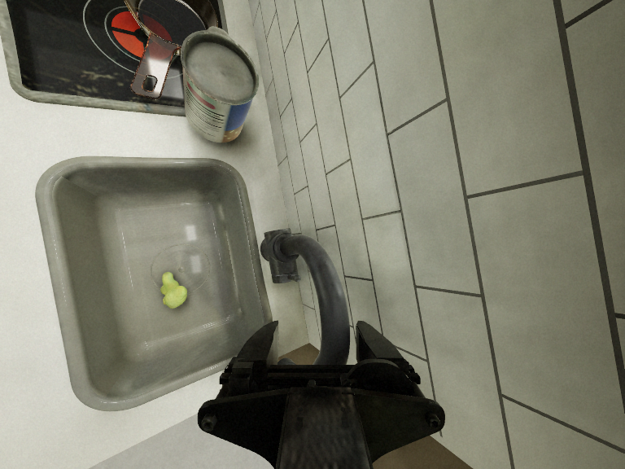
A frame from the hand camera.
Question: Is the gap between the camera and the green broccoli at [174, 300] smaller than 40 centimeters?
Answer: Yes

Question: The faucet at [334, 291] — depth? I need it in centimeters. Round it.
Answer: Close to 14 centimeters.

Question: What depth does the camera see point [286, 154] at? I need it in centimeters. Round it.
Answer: Around 27 centimeters.

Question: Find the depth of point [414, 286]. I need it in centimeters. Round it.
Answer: 14 centimeters.

